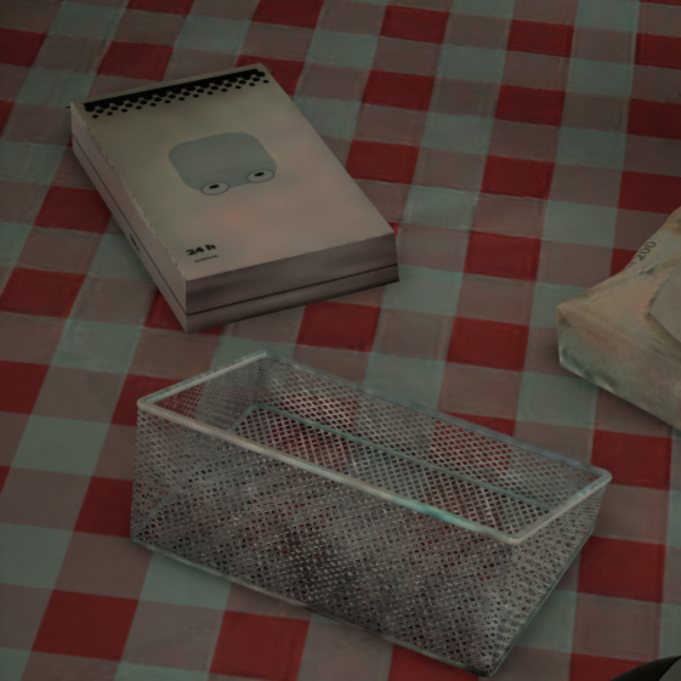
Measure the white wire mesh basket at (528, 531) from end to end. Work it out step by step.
True span ≈ 20.8 cm
Edge pixels: (137, 428), (559, 578)
Apparent span = √((559 - 137)² + (578 - 428)²) = 448 px
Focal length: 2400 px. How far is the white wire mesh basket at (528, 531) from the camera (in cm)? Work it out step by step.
Depth = focal length · true span / apparent span = 2400 · 20.8 / 448 = 111.4 cm
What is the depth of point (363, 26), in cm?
153.6
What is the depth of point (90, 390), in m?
1.233
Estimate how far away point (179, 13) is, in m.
1.533
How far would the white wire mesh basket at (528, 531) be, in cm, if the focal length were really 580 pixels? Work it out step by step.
Depth = focal length · true span / apparent span = 580 · 20.8 / 448 = 26.9 cm
